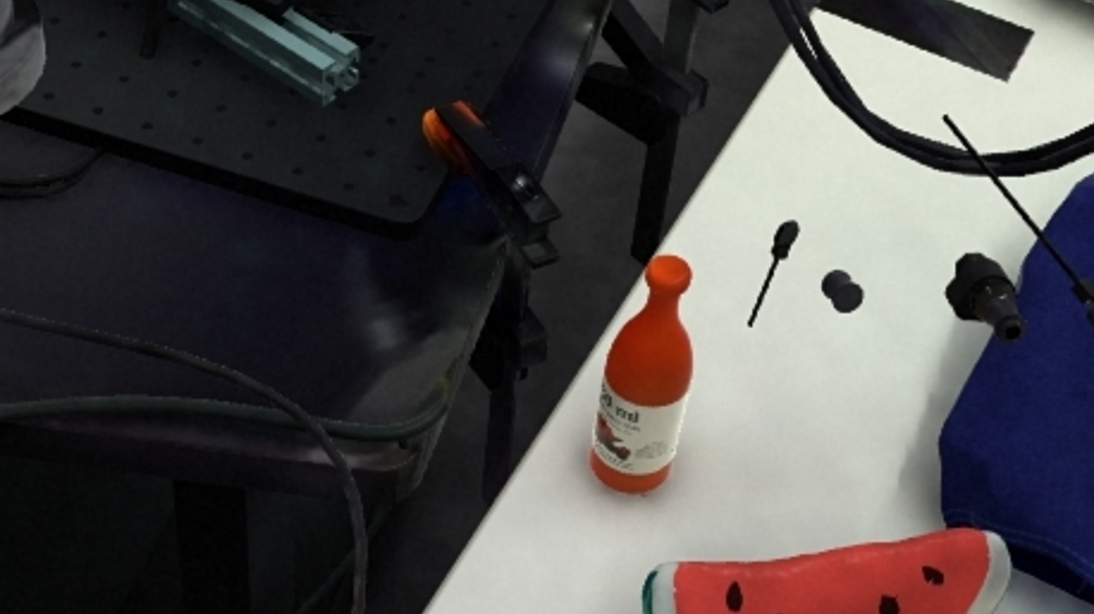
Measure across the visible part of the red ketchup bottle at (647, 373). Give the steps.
Real span ~ 3.2 cm
Edge pixels: (604, 365), (689, 382)
Span in the image = sqrt((689 - 604)**2 + (382 - 365)**2) = 87 px
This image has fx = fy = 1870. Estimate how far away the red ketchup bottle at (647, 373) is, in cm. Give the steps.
Distance from the camera = focal length * real span / span in the image = 1870 * 3.2 / 87 = 68.8 cm
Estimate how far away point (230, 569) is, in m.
1.264
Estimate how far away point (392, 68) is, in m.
0.934
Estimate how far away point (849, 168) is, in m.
0.881
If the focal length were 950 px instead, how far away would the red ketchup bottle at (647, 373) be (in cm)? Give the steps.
Distance from the camera = focal length * real span / span in the image = 950 * 3.2 / 87 = 34.9 cm
